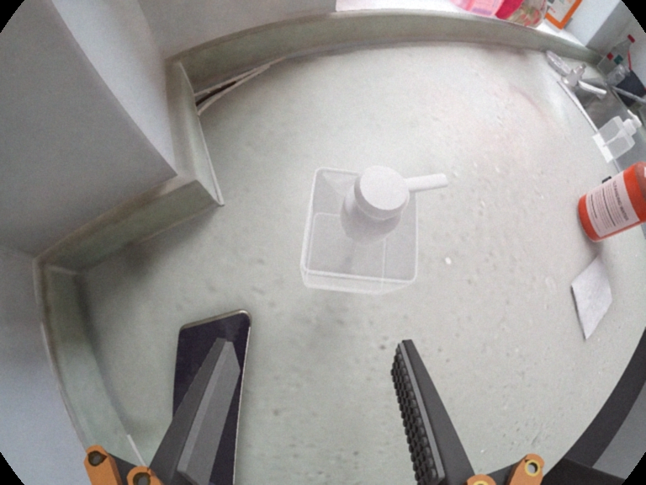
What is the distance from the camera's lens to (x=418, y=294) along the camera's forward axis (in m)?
0.206

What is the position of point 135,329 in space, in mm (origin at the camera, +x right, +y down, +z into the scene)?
(-167, 77, 185)

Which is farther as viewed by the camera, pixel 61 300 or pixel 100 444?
pixel 61 300

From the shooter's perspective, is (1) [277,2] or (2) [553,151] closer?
(1) [277,2]

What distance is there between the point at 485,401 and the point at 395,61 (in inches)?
15.87

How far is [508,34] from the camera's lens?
310 mm

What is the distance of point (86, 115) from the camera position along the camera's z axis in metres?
0.086

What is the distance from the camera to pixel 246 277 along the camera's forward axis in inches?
8.03

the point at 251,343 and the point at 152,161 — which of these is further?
the point at 251,343

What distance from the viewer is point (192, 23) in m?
0.188

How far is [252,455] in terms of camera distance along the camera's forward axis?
0.536ft

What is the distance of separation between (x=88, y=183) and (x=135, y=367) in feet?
0.523

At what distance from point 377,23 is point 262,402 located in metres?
0.436

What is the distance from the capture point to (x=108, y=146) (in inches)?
4.43

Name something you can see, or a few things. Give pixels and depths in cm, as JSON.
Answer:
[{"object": "clear square pump bottle", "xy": [608, 148], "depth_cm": 26.1}, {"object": "silver sink fixture", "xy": [569, 82], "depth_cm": 32.4}, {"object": "orange bottle", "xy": [618, 210], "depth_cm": 16.9}, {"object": "white tissue paper", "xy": [594, 278], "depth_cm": 21.2}]

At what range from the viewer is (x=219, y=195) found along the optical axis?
218mm

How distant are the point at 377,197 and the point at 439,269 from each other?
142 millimetres

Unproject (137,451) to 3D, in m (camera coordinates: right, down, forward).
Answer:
(-0.174, 0.197, 0.149)
